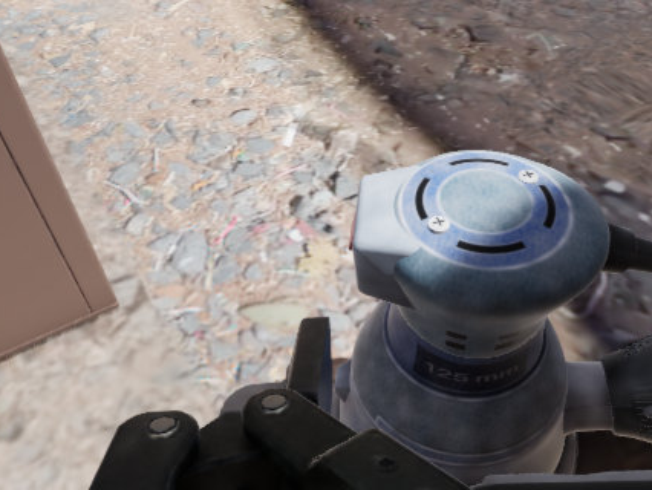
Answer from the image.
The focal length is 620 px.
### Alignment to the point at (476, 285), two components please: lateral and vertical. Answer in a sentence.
To aim the arm at the point at (476, 285), jog it 0.002 m to the left and 0.006 m up.

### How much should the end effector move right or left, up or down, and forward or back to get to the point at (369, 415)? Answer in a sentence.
Getting the fingertips onto the point at (369, 415) requires moving 0.035 m to the left, 0.070 m down and 0.061 m forward.

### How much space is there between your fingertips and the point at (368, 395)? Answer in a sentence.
The gap from the gripper tips to the point at (368, 395) is around 0.095 m.

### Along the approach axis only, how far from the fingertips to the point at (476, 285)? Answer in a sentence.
The point at (476, 285) lies ahead of the gripper tips, along the gripper axis, by 0.014 m.

